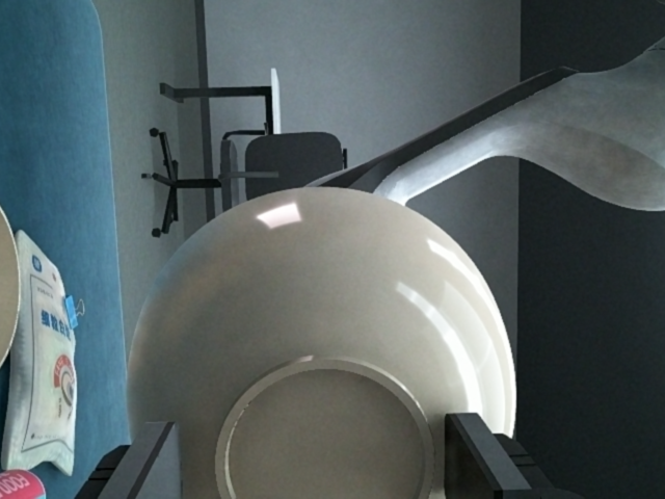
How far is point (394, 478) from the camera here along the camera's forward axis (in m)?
0.14

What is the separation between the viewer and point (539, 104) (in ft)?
1.44

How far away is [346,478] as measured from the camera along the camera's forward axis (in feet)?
0.47

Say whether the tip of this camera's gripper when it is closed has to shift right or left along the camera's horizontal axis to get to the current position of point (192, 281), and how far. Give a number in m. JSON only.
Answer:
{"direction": "left", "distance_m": 0.031}

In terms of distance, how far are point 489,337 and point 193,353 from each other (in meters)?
0.07

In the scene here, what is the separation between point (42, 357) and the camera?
1.810 ft

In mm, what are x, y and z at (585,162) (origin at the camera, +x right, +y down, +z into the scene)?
(175, -60, 444)

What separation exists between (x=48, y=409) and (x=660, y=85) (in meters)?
0.54

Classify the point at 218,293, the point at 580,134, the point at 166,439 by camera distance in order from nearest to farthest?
the point at 166,439 < the point at 218,293 < the point at 580,134

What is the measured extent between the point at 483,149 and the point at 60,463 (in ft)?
1.60

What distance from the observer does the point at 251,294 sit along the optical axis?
148 mm

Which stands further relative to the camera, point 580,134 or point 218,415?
point 580,134

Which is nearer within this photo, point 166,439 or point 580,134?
point 166,439

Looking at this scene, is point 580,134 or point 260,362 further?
point 580,134

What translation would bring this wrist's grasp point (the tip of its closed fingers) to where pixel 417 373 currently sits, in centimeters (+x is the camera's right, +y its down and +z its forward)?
(2.3, -2.0, 0.0)

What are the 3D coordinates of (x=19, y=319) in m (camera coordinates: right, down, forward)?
(-0.266, 0.060, 0.537)

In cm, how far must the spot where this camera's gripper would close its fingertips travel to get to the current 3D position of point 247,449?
1.5

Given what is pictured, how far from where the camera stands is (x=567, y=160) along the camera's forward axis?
45.1 centimetres

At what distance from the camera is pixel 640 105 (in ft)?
1.40

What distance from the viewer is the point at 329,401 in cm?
14.2

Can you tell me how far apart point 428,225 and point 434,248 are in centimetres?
1.9

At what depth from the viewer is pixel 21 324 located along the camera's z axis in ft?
1.76

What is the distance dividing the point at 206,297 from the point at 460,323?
6.2 centimetres

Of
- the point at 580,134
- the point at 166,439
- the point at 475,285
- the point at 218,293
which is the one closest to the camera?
the point at 166,439

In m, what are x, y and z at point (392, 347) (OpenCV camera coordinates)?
(0.013, 0.022, 0.144)

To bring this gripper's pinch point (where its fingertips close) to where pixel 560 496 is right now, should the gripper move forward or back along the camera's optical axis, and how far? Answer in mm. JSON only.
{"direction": "back", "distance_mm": 42}
